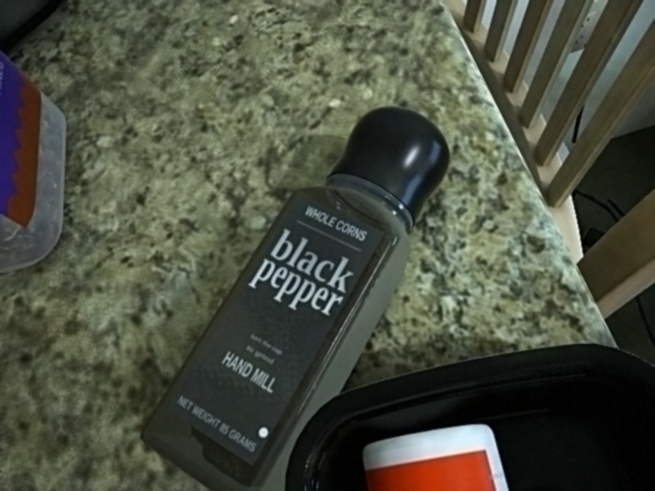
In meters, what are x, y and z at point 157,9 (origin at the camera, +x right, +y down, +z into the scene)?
(-0.114, -0.158, 0.360)

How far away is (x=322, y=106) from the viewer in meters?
0.308

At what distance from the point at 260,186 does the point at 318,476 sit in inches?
6.08

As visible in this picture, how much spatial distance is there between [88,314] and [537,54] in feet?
2.967

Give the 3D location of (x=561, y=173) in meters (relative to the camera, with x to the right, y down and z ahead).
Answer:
(0.210, -0.065, 0.483)

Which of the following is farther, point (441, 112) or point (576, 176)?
point (576, 176)

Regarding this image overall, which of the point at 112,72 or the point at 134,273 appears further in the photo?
the point at 112,72

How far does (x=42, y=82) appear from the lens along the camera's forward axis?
352 millimetres

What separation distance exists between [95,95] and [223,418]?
0.239 metres

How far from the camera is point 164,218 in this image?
0.297m

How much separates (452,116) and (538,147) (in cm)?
27.5

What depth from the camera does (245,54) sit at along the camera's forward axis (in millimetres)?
332

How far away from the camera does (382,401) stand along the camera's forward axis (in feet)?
0.657

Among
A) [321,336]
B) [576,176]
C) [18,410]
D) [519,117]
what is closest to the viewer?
[321,336]

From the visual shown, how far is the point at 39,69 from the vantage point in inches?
14.06

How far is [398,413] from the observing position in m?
0.210

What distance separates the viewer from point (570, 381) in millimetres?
203

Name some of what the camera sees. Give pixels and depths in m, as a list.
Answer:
- black pepper bottle (269,363): 0.202 m
